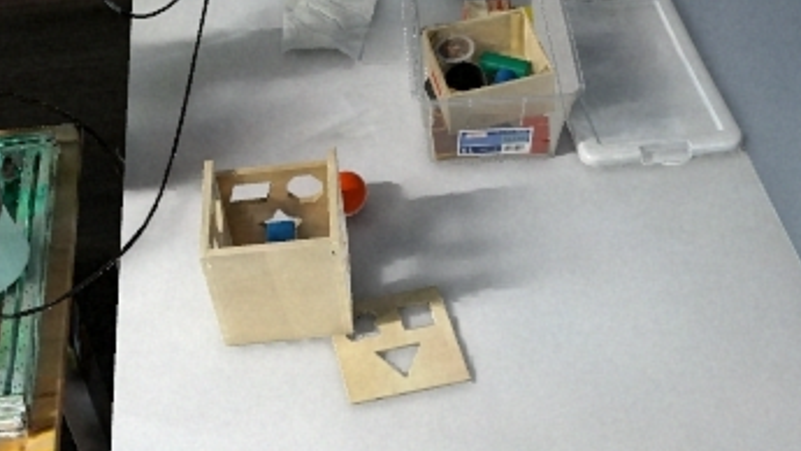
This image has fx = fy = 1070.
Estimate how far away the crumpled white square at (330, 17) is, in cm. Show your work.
Real span ≈ 12.5 cm
Edge pixels: (283, 11), (368, 22)
Span in pixels = sqrt((368 - 283)^2 + (22 - 11)^2) = 86 px
Depth = focal length * real span / span in pixels = 1070 * 12.5 / 86 = 155.5 cm
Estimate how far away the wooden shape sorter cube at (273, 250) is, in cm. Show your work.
Real span ≈ 18.8 cm
Edge pixels: (264, 165), (283, 341)
Span in pixels = sqrt((283 - 264)^2 + (341 - 165)^2) = 177 px
Depth = focal length * real span / span in pixels = 1070 * 18.8 / 177 = 113.6 cm
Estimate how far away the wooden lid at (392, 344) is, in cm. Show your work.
Real span ≈ 12.8 cm
Edge pixels: (336, 356), (454, 332)
Span in pixels = sqrt((454 - 336)^2 + (356 - 332)^2) = 120 px
Depth = focal length * real span / span in pixels = 1070 * 12.8 / 120 = 114.1 cm
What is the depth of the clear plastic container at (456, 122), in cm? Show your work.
Real span ≈ 20.2 cm
Edge pixels: (406, 56), (575, 45)
Span in pixels = sqrt((575 - 406)^2 + (56 - 45)^2) = 169 px
Depth = focal length * real span / span in pixels = 1070 * 20.2 / 169 = 127.9 cm
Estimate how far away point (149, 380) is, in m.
1.13
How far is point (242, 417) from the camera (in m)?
1.10
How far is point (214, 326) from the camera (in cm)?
117.6
